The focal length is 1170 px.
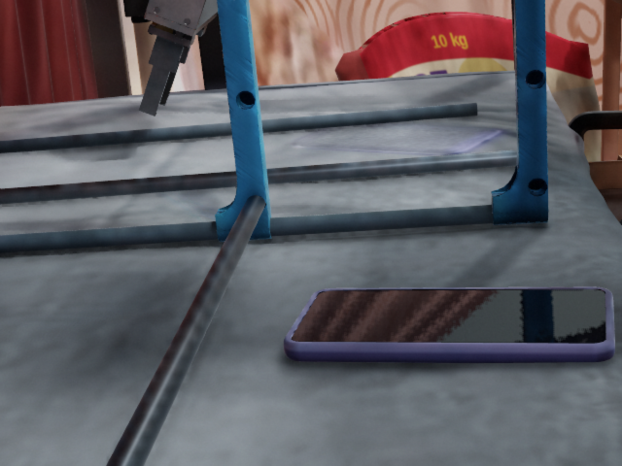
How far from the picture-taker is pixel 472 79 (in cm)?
125.8

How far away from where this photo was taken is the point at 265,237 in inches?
30.39

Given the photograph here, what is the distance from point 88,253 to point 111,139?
0.34 metres

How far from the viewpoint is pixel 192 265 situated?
0.74 metres

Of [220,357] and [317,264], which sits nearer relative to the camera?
[220,357]

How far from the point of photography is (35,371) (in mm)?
593

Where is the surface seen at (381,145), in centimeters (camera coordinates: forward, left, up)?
(101.4, -6.1, 7.6)

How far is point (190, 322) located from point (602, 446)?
19.5 cm

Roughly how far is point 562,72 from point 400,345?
1573mm

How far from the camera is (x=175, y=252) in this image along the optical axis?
0.77 meters

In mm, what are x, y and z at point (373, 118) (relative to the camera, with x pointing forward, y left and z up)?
(1090, -58, 106)

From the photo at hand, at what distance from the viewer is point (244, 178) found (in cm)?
75.9

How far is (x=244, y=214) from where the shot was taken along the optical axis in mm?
720

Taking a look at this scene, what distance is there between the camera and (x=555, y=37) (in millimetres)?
2017

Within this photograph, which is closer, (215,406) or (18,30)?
(215,406)

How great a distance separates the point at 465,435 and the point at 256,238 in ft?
1.03

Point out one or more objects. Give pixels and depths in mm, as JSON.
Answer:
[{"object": "grey metal rod", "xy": [501, 159], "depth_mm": 897}, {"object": "phone", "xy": [357, 316], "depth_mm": 601}]

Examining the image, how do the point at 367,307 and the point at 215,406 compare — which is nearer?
the point at 215,406
